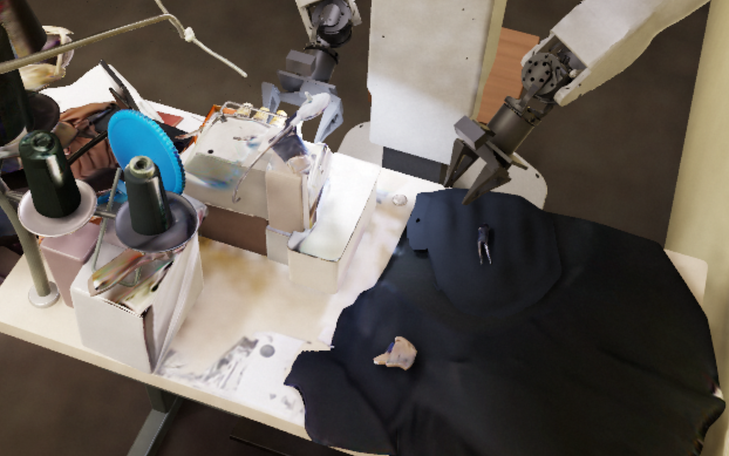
Find the distance between the dark garment @ 539,265 and the surface at 690,299. (in meters)
Around 0.24 metres.
What's the 3D distance the surface at 35,374 to the black thread cone @ 52,160, in meters?
Around 1.19 metres.
distance camera the dark garment @ 539,265
(in meters)
Around 1.43 metres.
please estimate depth for the surface at 134,441
(in meters)
Around 2.06 metres.
Does the black thread cone @ 52,160 lie farther from the camera than the surface at 387,440? (yes/no)
No.
